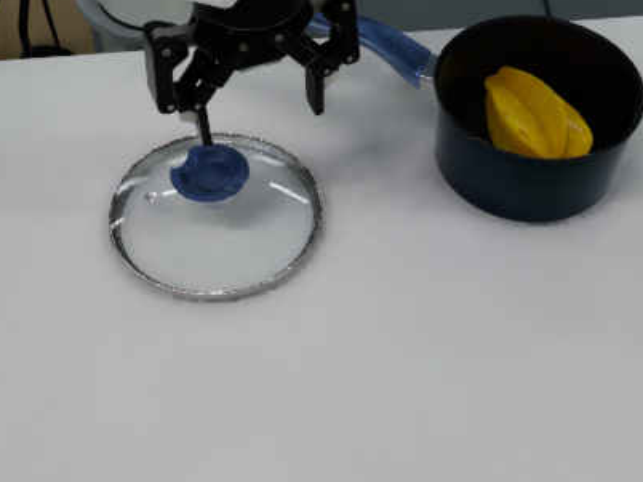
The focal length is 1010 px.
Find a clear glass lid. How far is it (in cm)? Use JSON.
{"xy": [266, 212], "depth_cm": 80.6}
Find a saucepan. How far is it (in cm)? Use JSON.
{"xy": [535, 50], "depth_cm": 89.8}
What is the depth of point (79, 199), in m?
0.834
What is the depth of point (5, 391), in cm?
72.3
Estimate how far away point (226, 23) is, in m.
0.637
